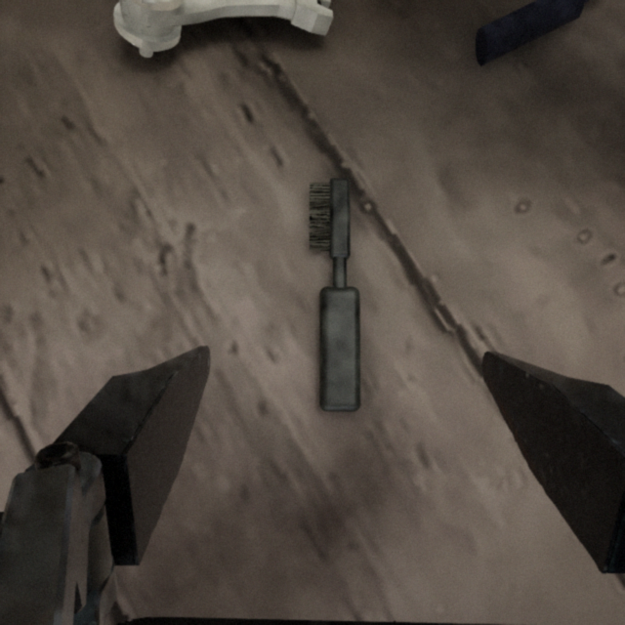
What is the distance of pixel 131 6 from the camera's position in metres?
0.197

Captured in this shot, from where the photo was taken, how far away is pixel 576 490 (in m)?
0.085

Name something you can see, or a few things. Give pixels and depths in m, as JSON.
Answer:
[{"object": "small dark grey brush", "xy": [339, 359], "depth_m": 0.197}, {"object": "dark blue handled screwdriver", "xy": [527, 28], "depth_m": 0.219}]

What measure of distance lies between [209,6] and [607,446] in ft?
0.729

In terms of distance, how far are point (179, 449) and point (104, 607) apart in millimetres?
35

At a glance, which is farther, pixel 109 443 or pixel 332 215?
pixel 332 215

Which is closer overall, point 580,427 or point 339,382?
point 580,427

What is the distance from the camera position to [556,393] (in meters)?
0.092

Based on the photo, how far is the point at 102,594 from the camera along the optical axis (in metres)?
0.067

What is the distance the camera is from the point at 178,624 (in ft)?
0.140

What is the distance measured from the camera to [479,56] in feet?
0.738

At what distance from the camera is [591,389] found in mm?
93

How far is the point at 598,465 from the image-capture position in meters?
0.079

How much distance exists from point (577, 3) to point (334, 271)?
167 millimetres

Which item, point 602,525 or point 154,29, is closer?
point 602,525

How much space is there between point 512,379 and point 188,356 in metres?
0.075

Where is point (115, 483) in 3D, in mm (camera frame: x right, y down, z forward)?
(-29, 25, 72)

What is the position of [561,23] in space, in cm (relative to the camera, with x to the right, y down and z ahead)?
(11.5, -13.4, 22.6)
